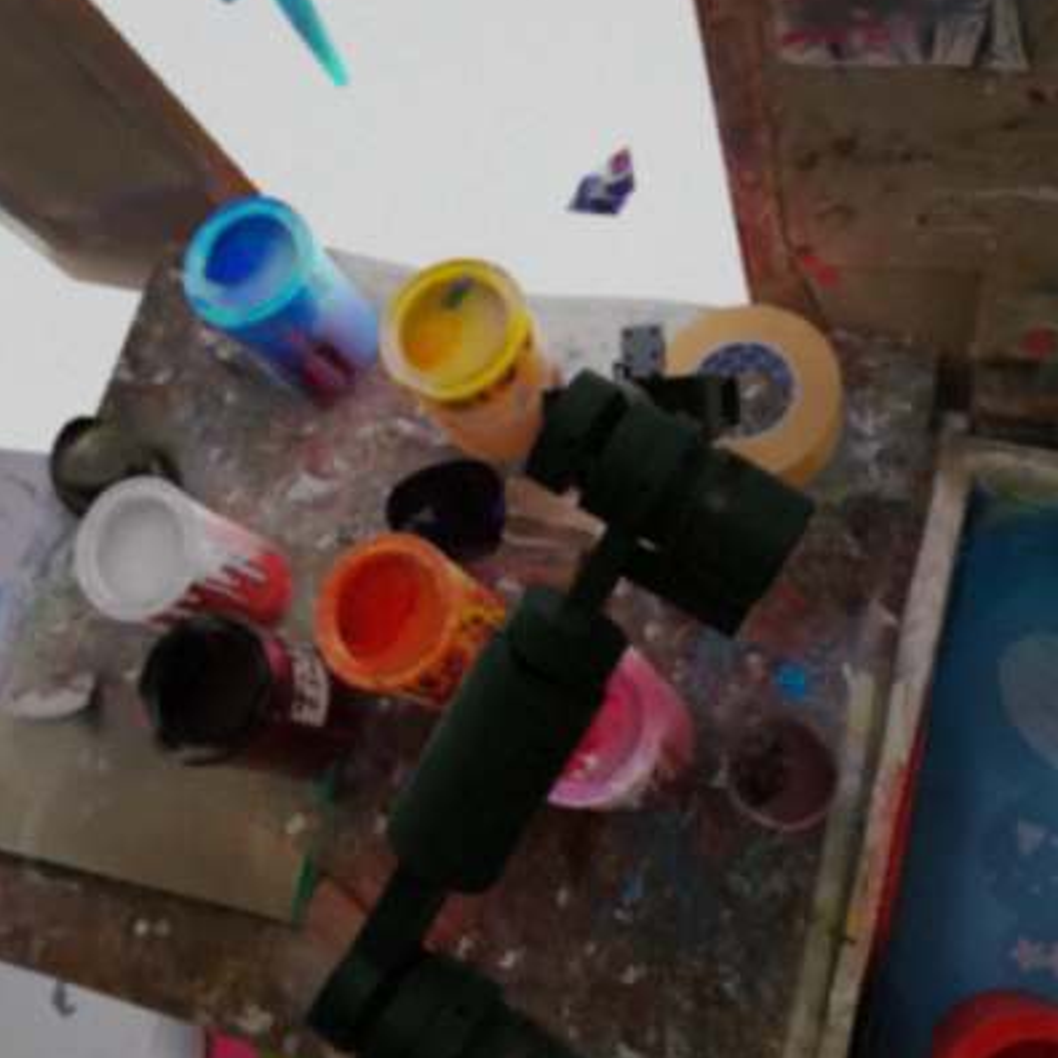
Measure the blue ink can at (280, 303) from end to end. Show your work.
Real size ~ 18.3 cm
Edges: (211, 216), (347, 388)
Size in pixels = sqrt((347 - 211)**2 + (388 - 216)**2) = 219 px
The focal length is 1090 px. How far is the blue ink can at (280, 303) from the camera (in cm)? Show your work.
Distance = focal length * real size / size in pixels = 1090 * 18.3 / 219 = 91.1 cm
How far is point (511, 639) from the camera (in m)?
0.48
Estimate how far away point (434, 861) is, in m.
0.50
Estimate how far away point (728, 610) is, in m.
0.47
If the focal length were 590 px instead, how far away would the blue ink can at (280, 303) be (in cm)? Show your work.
Distance = focal length * real size / size in pixels = 590 * 18.3 / 219 = 49.3 cm
